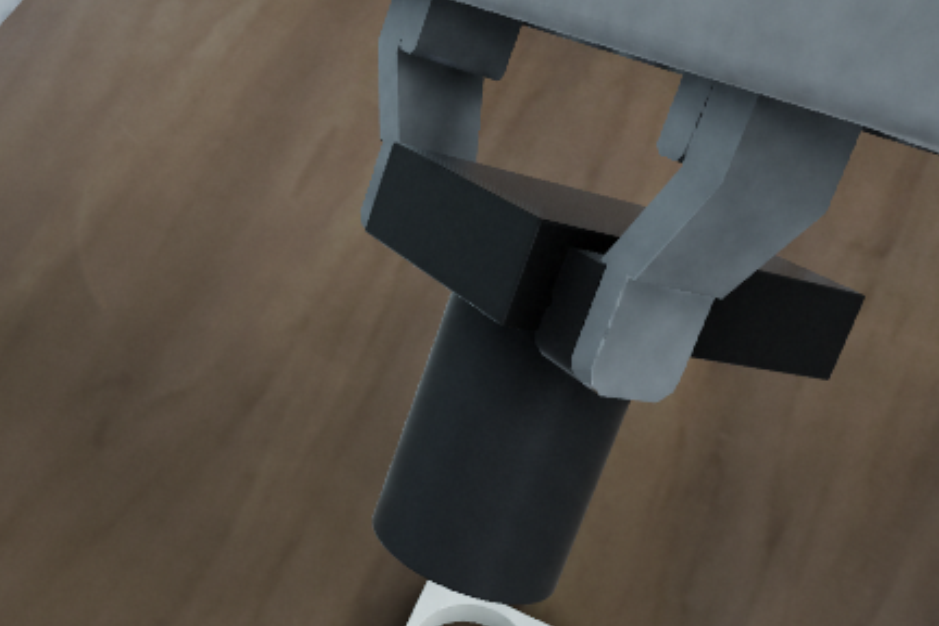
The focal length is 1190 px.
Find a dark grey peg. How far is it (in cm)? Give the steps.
Pixel: (546, 444)
Endpoints: (475, 597), (508, 171)
Apparent size = √((508 - 475)² + (597 - 171)²) = 427 px
Actual size ≈ 7.3 cm
Depth = focal length · actual size / apparent size = 1190 · 7.3 / 427 = 20.3 cm
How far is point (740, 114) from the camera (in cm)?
15.1
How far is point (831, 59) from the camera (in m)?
0.131
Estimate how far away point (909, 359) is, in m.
0.462
